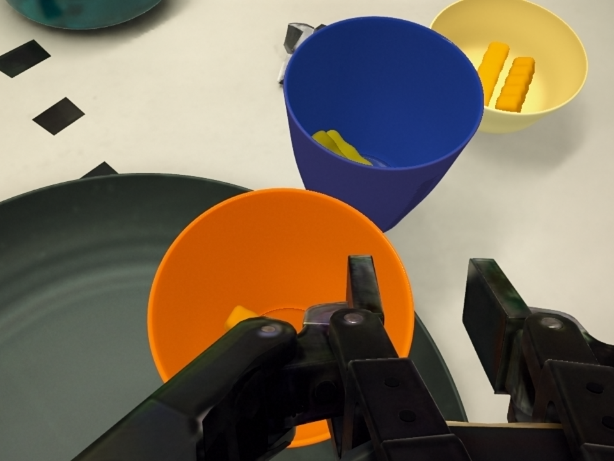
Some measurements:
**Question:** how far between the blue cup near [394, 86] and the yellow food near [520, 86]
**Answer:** 7.4 cm.

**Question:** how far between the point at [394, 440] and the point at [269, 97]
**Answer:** 26.4 cm.

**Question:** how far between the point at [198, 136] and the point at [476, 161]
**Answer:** 14.8 cm.

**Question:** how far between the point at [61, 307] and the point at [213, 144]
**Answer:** 11.2 cm.

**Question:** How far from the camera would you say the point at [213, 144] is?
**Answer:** 30.7 cm.

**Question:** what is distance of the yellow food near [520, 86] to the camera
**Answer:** 29.9 cm.

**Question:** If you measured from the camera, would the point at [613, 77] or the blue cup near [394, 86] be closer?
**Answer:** The blue cup near [394, 86].

